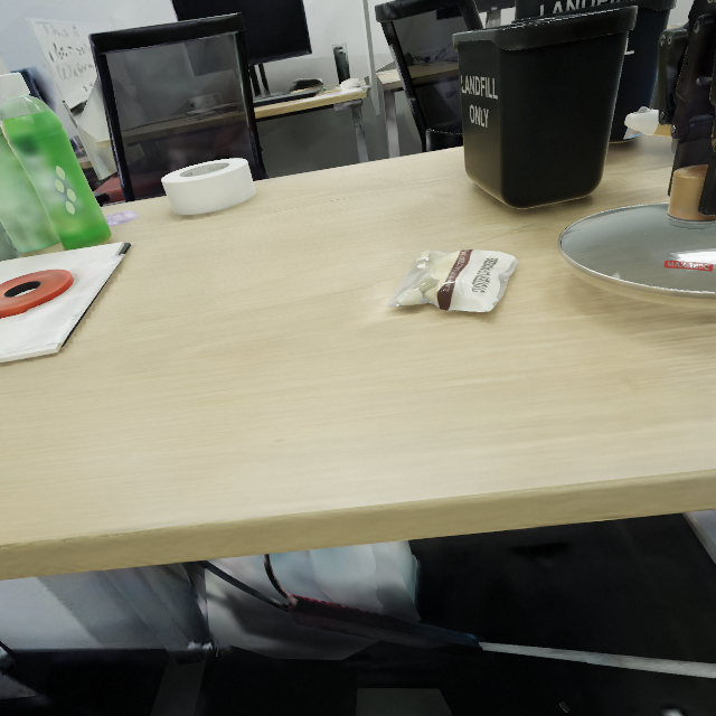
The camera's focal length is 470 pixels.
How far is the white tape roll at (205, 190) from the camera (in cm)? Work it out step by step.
Real size: about 13.0 cm
Edges: (167, 197), (251, 176)
Size in the image = sqrt((251 - 167)^2 + (197 - 176)^2) = 87 px
Depth = focal length * real size / size in the image = 470 * 13.0 / 87 = 70.2 cm
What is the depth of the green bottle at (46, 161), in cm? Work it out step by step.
Real size: about 6.4 cm
Edges: (26, 173), (72, 148)
Size in the image = sqrt((72 - 26)^2 + (173 - 148)^2) = 52 px
Depth = focal length * real size / size in the image = 470 * 6.4 / 52 = 57.8 cm
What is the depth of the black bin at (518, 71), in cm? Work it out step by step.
Real size: about 16.2 cm
Edges: (544, 17), (561, 201)
Size in the image = sqrt((561 - 544)^2 + (201 - 17)^2) = 185 px
Depth = focal length * real size / size in the image = 470 * 16.2 / 185 = 41.2 cm
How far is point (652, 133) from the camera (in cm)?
39.6
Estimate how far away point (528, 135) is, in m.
0.45
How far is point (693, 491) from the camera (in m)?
0.21
